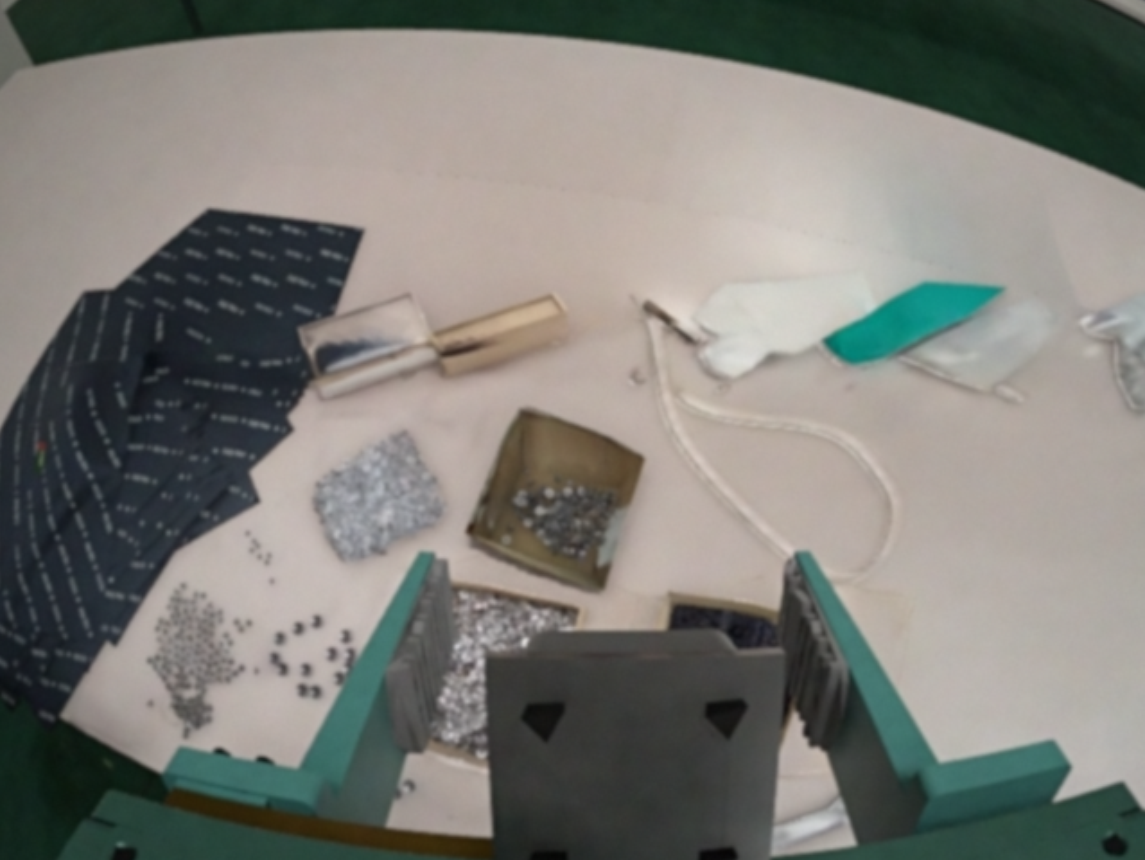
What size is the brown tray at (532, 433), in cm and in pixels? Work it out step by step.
Physical span ~ 14.4 cm
Opposite edges: (533, 565), (583, 425)
Apparent span = sqrt((583 - 533)**2 + (565 - 425)**2) = 149 px
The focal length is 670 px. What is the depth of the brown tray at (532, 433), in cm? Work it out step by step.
Depth = focal length * physical span / apparent span = 670 * 14.4 / 149 = 64.8 cm
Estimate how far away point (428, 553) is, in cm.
15.4
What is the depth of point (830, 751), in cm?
12.0
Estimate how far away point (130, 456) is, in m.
0.653
